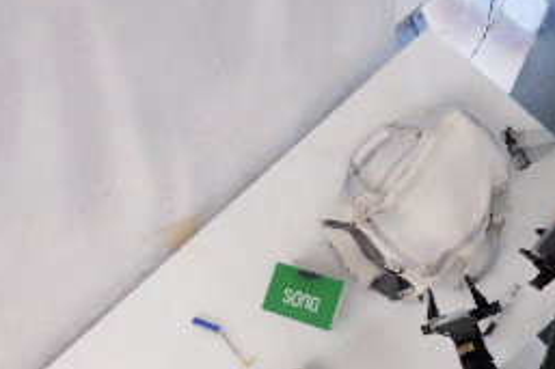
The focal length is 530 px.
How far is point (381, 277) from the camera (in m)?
1.287
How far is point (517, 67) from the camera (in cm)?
208.5
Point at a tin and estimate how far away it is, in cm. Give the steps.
Pixel: (325, 301)
Edge pixels: (270, 284), (341, 308)
Size in pixels = √((341 - 270)² + (308 - 284)²) = 75 px
Physical size ≈ 17.7 cm
Distance = focal length × physical size / size in pixels = 530 × 17.7 / 75 = 125.1 cm
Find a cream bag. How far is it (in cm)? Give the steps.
Pixel: (432, 180)
Edge pixels: (379, 293), (473, 112)
Size in pixels = √((473 - 379)² + (293 - 112)²) = 204 px
Physical size ≈ 46.4 cm
Distance = focal length × physical size / size in pixels = 530 × 46.4 / 204 = 120.5 cm
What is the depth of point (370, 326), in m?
1.298
